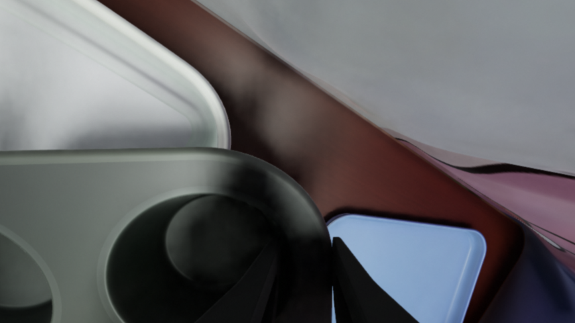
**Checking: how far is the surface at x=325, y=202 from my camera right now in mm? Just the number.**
250

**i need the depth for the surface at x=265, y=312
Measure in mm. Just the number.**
88

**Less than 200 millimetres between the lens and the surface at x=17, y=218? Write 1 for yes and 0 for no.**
1

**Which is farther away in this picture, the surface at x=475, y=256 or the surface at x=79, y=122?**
surface at x=475, y=256

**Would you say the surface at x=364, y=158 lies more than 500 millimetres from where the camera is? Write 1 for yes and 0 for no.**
0

